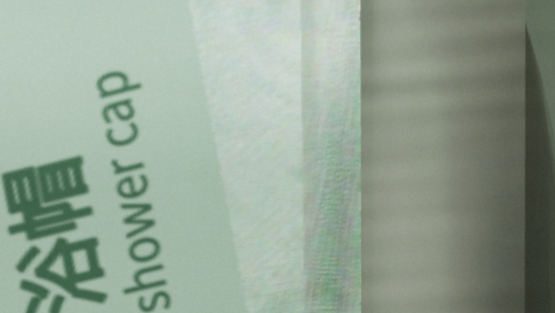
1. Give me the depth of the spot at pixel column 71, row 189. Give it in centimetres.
22.1 cm
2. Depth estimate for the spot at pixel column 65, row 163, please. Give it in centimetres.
22.0 cm
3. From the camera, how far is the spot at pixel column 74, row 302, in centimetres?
23.0 cm
